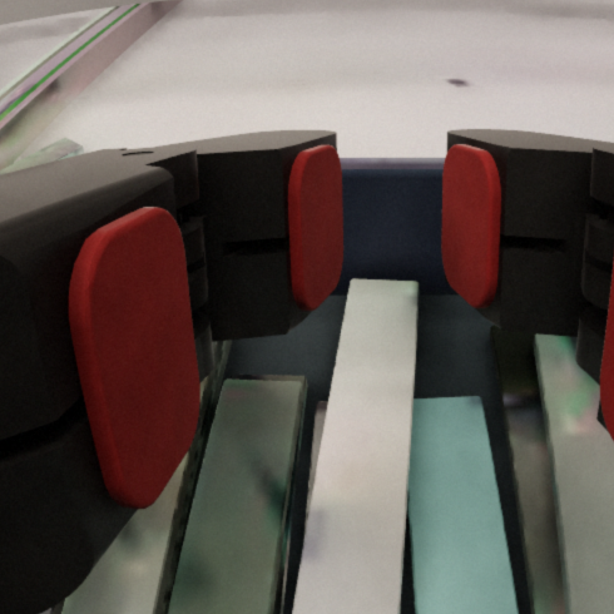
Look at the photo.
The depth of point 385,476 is 16.0 centimeters.
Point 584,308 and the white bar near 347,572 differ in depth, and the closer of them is point 584,308.
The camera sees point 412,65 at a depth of 41.5 centimeters.
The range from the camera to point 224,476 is 16.5 centimeters.
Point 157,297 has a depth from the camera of 7.6 centimeters.
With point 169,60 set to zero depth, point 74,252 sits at -40.2 centimeters.
